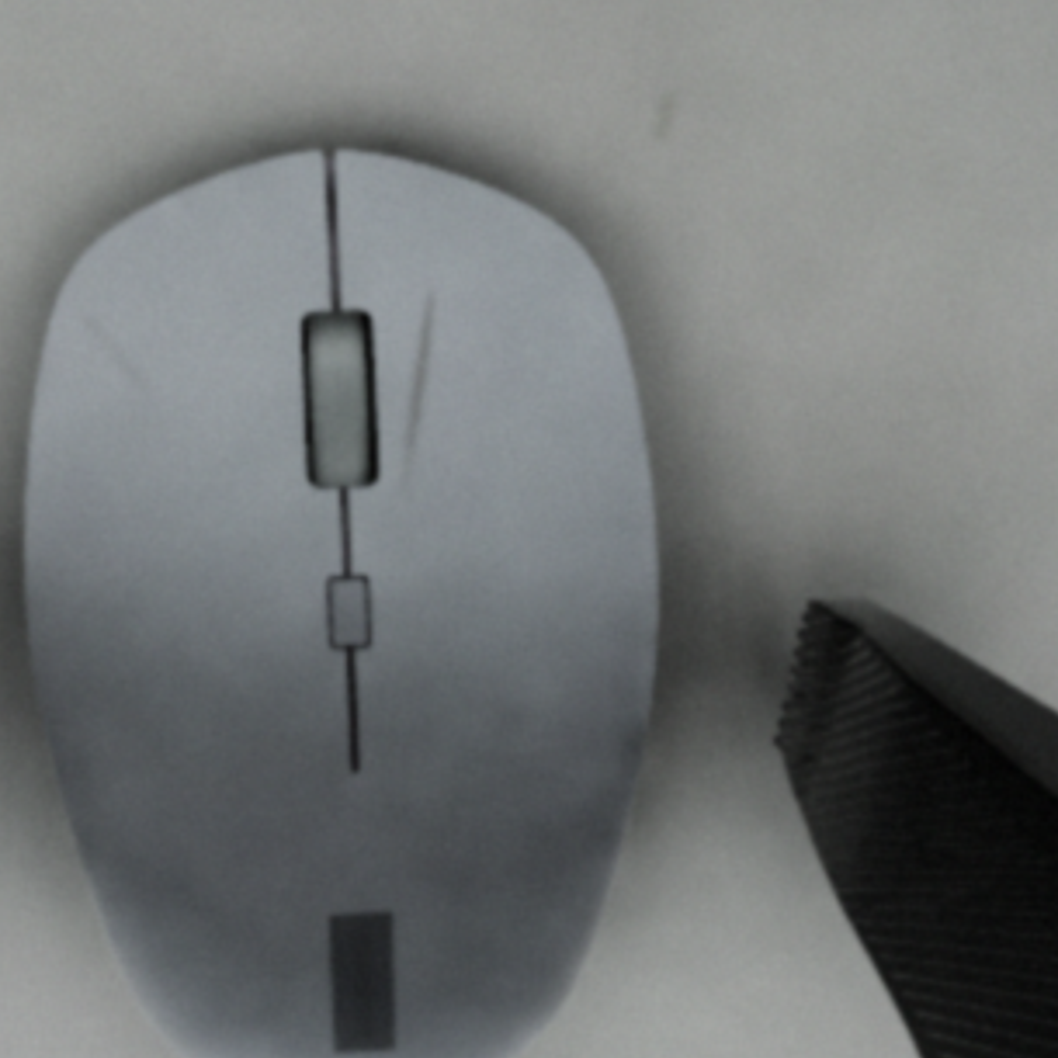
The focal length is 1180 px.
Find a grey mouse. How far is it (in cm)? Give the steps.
Position in the image: (279, 556)
Edge pixels: (28, 631), (654, 631)
Apparent size = 654 - 28 = 626 px
Physical size ≈ 5.8 cm
Distance = focal length · physical size / apparent size = 1180 · 5.8 / 626 = 10.9 cm
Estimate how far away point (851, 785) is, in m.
0.115
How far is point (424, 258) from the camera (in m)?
0.108
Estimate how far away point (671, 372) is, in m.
0.129
